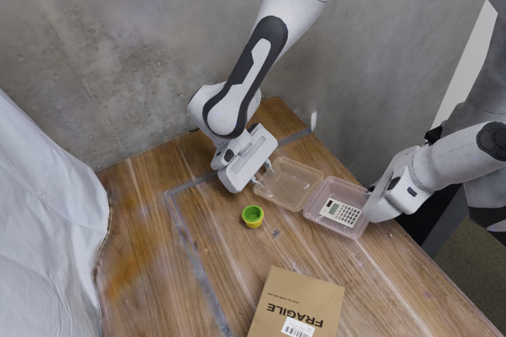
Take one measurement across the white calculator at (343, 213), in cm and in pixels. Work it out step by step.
True size ≈ 8.5 cm
Opposite edges: (324, 205), (357, 219)
Apparent size = √((357 - 324)² + (219 - 205)²) = 36 px
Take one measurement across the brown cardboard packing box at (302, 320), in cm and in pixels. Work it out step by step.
True size ≈ 14.7 cm
Opposite edges: (257, 306), (336, 332)
Apparent size = √((336 - 257)² + (332 - 306)²) = 83 px
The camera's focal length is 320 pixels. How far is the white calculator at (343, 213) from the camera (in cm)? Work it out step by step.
Distance from the camera = focal length × true size / apparent size = 320 × 8.5 / 36 = 75.6 cm
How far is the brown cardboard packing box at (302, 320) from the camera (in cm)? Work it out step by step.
Distance from the camera = focal length × true size / apparent size = 320 × 14.7 / 83 = 56.7 cm
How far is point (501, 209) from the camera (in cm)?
53.4
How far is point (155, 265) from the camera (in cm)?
82.0
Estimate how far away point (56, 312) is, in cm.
58.4
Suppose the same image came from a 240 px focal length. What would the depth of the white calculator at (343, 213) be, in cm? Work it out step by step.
Distance from the camera = focal length × true size / apparent size = 240 × 8.5 / 36 = 56.7 cm
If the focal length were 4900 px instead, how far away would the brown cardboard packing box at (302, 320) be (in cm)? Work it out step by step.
Distance from the camera = focal length × true size / apparent size = 4900 × 14.7 / 83 = 867.8 cm
